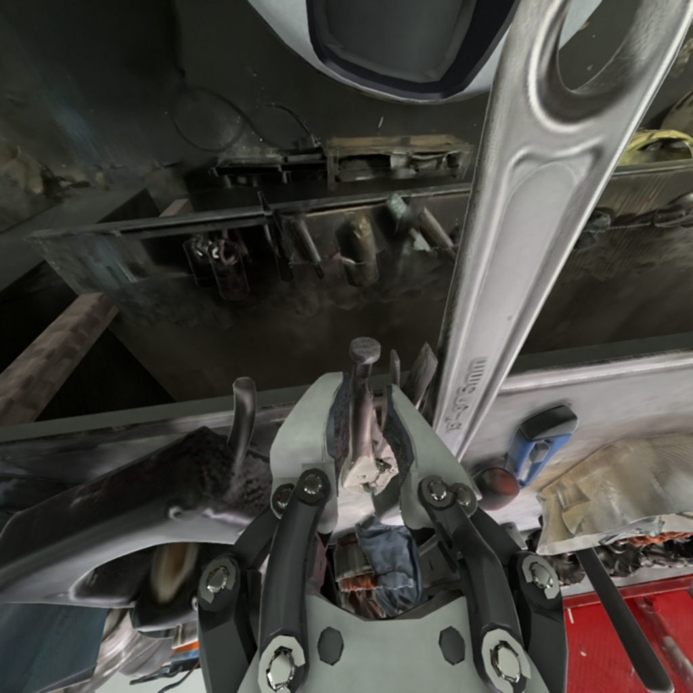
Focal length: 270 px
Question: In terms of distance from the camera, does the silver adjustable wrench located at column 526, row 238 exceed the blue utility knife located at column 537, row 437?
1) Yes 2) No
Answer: 2)

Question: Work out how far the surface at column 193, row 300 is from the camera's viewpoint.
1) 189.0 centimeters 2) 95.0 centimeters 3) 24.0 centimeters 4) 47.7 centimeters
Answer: 4)

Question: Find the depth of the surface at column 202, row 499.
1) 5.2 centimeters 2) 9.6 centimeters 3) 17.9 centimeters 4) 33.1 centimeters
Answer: 2)

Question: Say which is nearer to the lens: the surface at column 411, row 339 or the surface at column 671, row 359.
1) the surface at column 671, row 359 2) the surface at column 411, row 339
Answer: 1)

